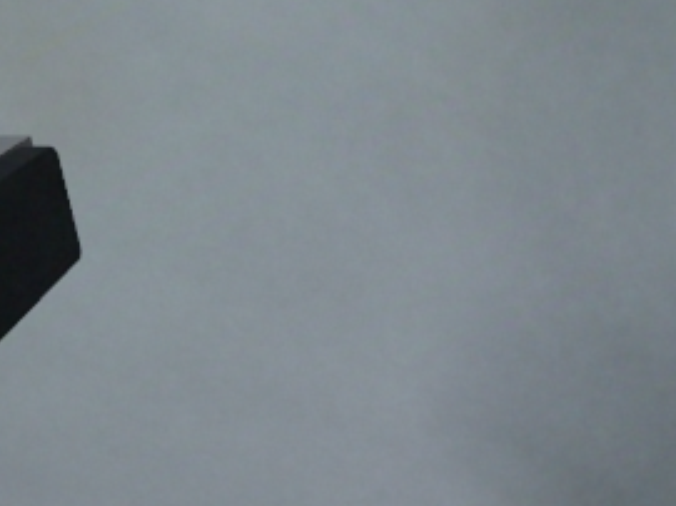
point (652, 392) depth value: 0.272m
point (362, 424) range from camera: 0.296m
point (333, 170) camera depth: 0.254m
